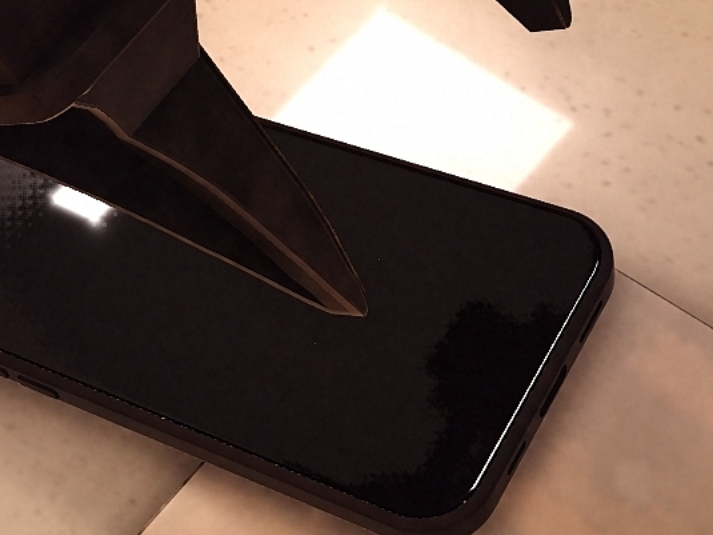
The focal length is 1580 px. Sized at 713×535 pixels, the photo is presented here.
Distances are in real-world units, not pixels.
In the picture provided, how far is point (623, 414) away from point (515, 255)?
0.04m

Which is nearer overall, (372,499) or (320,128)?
(372,499)

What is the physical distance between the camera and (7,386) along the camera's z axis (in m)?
0.36

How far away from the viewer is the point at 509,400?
0.31 metres

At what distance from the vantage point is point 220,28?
41.4 cm

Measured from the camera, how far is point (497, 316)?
0.32m

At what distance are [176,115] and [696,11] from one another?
229mm

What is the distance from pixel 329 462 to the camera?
30.7 centimetres

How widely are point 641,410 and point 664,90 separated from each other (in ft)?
0.34

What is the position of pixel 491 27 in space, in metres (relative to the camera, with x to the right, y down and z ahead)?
(0.035, -0.062, 0.411)

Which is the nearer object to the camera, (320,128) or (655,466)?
(655,466)

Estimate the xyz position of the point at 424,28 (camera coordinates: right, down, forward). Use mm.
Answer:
(18, -62, 411)

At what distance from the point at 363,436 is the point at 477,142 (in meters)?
0.11

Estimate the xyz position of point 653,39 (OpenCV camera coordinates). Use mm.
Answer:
(76, -58, 407)

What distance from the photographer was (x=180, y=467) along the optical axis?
0.35 meters

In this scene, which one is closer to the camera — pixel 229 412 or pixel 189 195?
pixel 189 195

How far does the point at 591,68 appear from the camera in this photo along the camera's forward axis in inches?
15.84

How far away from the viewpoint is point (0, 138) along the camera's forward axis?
240mm

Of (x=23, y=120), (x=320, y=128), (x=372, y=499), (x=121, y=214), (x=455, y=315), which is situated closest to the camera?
(x=23, y=120)

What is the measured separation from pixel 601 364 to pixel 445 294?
0.04 metres

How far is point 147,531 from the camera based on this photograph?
1.039 feet

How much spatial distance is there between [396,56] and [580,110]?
1.93 inches

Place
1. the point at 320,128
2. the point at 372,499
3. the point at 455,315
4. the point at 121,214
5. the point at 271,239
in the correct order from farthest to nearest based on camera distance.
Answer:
the point at 320,128 > the point at 121,214 > the point at 455,315 > the point at 372,499 > the point at 271,239
